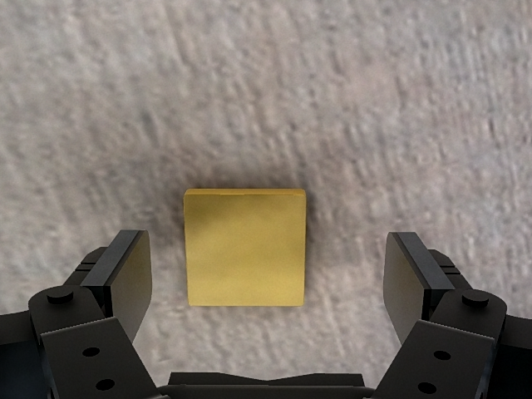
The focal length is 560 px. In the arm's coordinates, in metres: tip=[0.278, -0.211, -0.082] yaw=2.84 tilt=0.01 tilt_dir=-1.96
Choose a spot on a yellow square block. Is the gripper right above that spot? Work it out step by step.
Yellow square block: pixel (252, 224)
Where the gripper would land: (267, 248)
Offset right in the image ≈ -0.006 m
Offset up in the image ≈ 0.008 m
Image right, in the arm's axes = (cos(yaw), sin(yaw)) = (cos(2.84), sin(2.84)) = (-0.955, 0.297)
Image up, in the arm's axes = (-sin(yaw), cos(yaw)) = (-0.297, -0.955)
Move = offset right * image right + offset up * image up = -0.006 * (-0.955, 0.297) + 0.008 * (-0.297, -0.955) = (0.003, -0.009) m
Target = tip + move = (0.278, -0.211) + (0.003, -0.009) = (0.281, -0.220) m
Length of the move = sqrt(0.003^2 + (-0.009)^2) = 0.009 m
Lined up (within 0.02 m)? 0.009 < 0.02, so yes
